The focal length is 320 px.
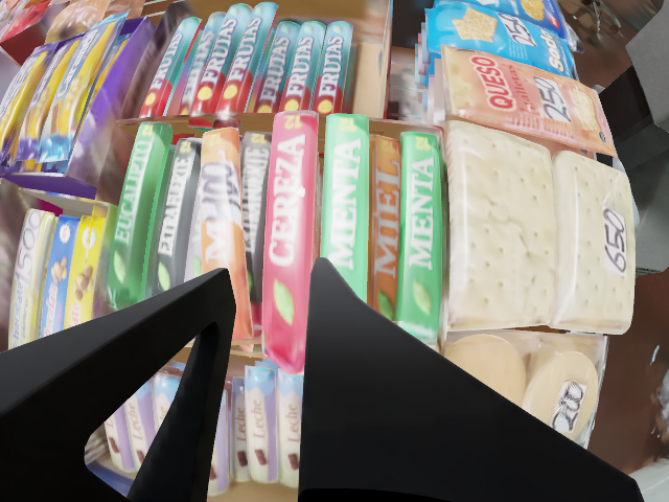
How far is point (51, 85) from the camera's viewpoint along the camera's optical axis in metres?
0.143

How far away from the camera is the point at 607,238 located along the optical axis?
0.425 feet

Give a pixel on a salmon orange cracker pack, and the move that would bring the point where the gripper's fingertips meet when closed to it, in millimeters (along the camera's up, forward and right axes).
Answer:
(509, 100), offset (90, 61, 111)

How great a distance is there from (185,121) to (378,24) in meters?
0.149

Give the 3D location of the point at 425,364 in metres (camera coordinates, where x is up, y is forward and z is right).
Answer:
(-0.010, 0.026, 0.008)

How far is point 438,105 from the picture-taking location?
16.9 cm

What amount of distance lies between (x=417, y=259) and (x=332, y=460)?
0.381ft

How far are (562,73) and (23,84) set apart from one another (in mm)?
388

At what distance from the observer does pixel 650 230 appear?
1.518 feet

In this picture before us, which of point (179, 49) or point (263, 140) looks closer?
point (263, 140)

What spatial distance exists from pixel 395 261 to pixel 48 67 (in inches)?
11.09

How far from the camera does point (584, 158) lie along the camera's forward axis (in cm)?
13.7

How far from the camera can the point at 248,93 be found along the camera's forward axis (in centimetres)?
15.7

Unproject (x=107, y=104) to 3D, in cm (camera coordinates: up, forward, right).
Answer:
(8.8, 14.7, -13.6)

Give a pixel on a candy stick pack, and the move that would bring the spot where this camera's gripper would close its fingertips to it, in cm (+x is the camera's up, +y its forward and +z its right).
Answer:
(294,204), offset (2.6, 3.4, 0.1)

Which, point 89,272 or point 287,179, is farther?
point 89,272

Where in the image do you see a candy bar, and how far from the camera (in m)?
(18, 112), 0.136 m

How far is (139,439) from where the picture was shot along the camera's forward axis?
116 millimetres

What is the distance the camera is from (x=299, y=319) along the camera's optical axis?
111 mm
